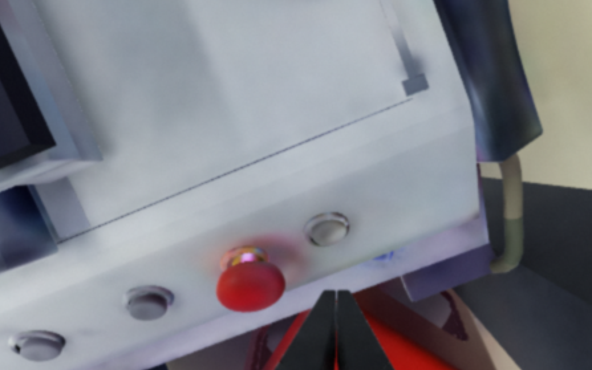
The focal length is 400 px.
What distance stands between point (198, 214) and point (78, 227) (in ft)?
0.15

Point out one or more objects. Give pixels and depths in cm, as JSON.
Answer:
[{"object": "red stop button", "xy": [232, 287], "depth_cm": 15.5}, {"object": "grey button", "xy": [31, 352], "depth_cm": 18.1}]

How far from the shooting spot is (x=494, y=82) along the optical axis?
0.17 meters

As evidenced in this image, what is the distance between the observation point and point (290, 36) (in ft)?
0.48

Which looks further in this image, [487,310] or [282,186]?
[487,310]

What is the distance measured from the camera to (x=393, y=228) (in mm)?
176

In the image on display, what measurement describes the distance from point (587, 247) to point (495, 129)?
0.16 meters

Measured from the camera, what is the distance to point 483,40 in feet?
0.57

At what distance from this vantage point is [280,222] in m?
0.16

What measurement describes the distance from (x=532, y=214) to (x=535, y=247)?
10.2 cm

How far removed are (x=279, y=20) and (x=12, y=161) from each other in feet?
0.30

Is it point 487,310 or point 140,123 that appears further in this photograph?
point 487,310

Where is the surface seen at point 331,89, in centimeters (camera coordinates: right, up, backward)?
(1.3, 3.4, -14.5)

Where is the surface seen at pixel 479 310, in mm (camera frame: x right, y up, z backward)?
(229, -157, -465)

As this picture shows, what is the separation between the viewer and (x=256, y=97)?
0.488 feet

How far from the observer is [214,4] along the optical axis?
14.9 cm

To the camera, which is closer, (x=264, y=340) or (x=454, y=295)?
(x=454, y=295)

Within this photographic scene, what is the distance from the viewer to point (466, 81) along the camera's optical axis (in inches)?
7.29
